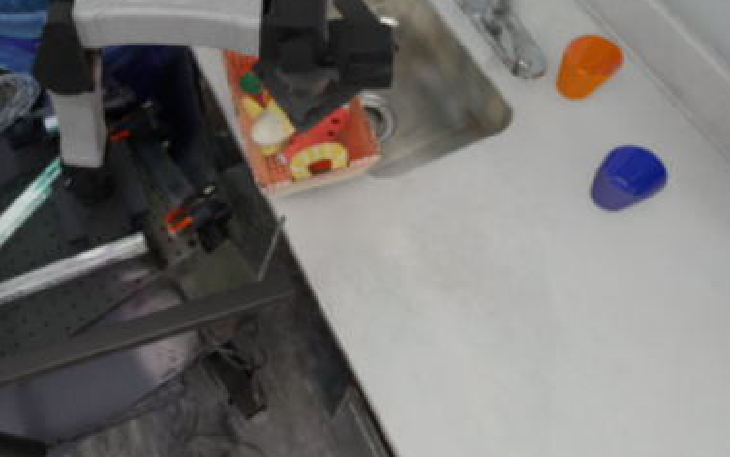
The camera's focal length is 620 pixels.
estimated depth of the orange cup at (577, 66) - 1.072 m
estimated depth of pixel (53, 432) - 0.835 m
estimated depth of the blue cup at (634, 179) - 0.992 m
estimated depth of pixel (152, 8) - 0.541 m
